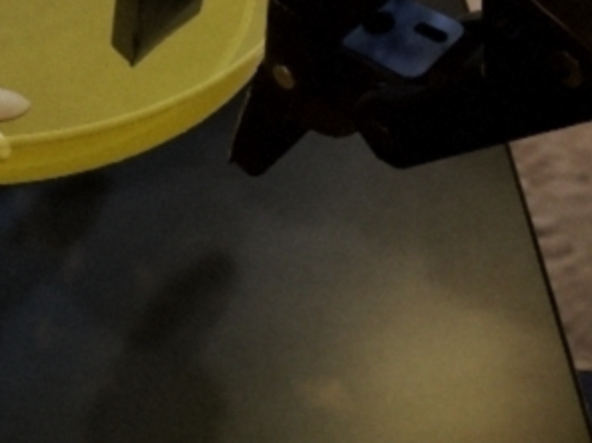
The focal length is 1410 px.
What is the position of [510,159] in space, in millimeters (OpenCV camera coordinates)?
(48, -14, 327)

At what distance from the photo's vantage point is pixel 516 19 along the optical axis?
190 mm

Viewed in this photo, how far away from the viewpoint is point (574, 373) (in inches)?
11.35

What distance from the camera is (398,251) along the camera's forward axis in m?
0.300

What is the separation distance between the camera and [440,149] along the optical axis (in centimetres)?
21.6

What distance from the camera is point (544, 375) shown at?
0.286 meters

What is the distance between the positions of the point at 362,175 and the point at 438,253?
2.5 cm

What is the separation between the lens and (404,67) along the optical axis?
22.4 cm

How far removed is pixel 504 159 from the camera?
32.6cm

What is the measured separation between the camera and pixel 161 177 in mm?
299

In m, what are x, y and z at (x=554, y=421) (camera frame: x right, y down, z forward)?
(0.050, 0.039, 0.278)

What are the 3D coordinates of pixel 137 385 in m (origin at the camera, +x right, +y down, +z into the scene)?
(-0.030, 0.031, 0.262)

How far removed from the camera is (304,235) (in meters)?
0.297

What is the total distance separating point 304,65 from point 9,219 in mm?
83
